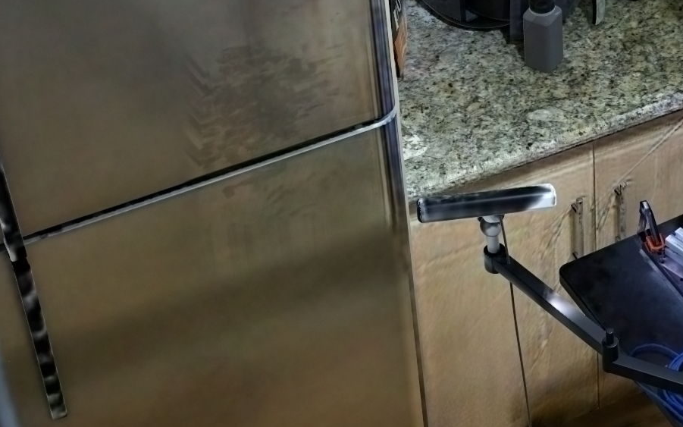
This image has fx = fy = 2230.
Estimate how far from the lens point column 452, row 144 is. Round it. approx. 13 ft
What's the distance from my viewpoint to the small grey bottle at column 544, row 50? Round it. approx. 14 ft
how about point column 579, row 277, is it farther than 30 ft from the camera no
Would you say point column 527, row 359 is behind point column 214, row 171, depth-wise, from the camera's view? yes
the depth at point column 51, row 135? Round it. approx. 11 ft
